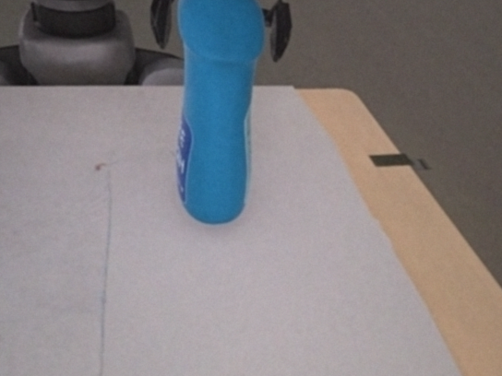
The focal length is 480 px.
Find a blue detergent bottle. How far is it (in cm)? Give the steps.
Position in the image: (215, 168)
Endpoints: (184, 80), (253, 81)
Apparent size = sqrt((253 - 184)^2 + (81 - 80)^2) = 69 px
True size ≈ 4.8 cm
Depth = focal length * true size / apparent size = 480 * 4.8 / 69 = 33.4 cm
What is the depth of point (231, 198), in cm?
35.5
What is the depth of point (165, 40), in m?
0.371
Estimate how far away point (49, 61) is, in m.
0.569
